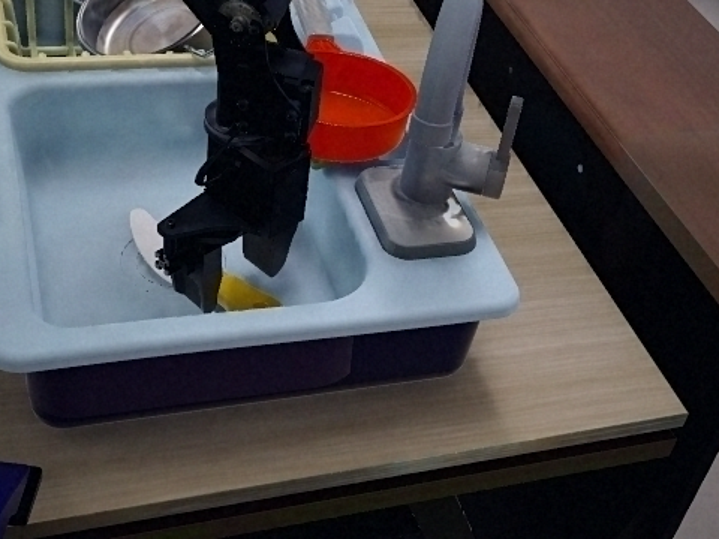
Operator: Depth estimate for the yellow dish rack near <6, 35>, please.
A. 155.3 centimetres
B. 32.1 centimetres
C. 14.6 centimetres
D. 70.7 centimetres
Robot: D
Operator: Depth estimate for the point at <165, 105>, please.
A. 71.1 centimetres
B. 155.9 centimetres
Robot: A
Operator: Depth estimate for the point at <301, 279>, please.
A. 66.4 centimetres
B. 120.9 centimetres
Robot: A
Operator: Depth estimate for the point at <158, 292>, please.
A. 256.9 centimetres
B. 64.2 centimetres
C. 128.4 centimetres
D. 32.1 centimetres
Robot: B
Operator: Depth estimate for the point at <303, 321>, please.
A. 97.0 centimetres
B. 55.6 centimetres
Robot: B
